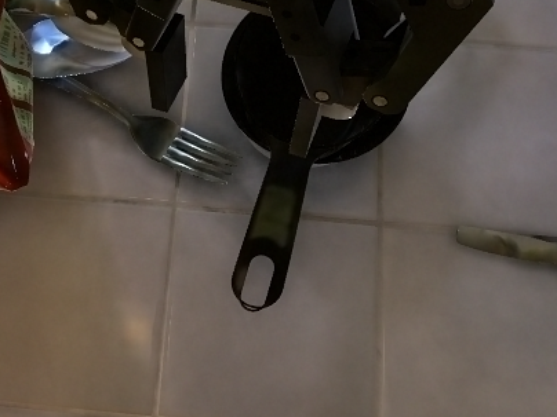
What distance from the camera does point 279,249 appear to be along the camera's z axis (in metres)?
0.290

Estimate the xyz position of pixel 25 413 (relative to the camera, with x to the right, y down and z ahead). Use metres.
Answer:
(-0.128, 0.104, 0.312)

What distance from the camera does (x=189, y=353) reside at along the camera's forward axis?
12.90 inches

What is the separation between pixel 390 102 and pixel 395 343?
0.173m

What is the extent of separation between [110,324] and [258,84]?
15.5 centimetres

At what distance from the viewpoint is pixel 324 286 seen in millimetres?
343

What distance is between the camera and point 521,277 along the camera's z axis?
357 millimetres

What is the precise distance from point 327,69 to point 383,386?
195mm

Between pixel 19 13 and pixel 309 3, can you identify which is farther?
pixel 19 13

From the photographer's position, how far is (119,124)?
349 mm

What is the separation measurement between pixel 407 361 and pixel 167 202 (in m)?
0.149

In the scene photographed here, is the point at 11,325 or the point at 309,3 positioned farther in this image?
the point at 11,325

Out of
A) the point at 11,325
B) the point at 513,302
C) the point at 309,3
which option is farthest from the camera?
the point at 513,302

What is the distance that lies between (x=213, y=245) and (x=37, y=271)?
0.096 meters

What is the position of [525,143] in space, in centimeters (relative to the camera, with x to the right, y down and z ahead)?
(13.7, -3.7, 37.3)

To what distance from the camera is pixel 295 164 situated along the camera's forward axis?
0.301 meters

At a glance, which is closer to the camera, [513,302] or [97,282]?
[97,282]

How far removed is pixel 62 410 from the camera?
31.4 centimetres

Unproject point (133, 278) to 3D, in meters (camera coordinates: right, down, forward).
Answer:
(-0.078, 0.038, 0.332)

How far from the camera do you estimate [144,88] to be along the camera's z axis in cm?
35.5

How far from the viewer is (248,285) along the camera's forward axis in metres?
0.338

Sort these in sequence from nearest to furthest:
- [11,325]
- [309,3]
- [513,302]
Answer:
[309,3], [11,325], [513,302]
